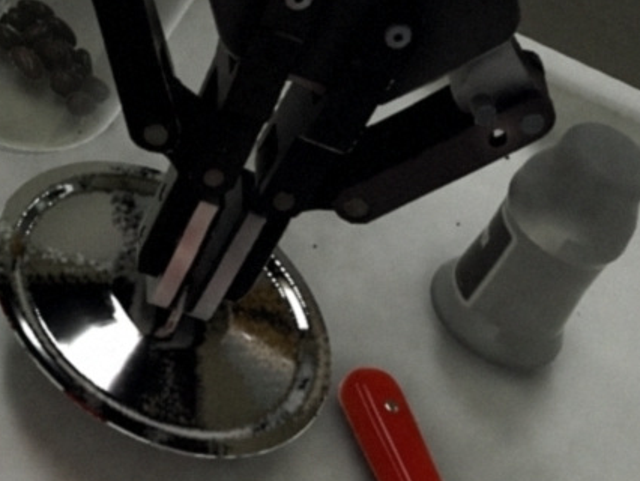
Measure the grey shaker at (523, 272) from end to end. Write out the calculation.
Physical span ≈ 7.8 cm
Opposite edges: (470, 353), (618, 130)
Span in pixels = √((618 - 470)² + (353 - 130)²) = 268 px
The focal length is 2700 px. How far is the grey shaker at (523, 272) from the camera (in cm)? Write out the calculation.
Distance from the camera = focal length × physical span / span in pixels = 2700 × 7.8 / 268 = 78.6 cm
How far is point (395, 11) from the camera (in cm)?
63.0
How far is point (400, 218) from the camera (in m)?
0.819
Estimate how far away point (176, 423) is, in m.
0.683
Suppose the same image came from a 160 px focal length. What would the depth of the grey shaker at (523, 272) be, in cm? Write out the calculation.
Distance from the camera = focal length × physical span / span in pixels = 160 × 7.8 / 268 = 4.7 cm
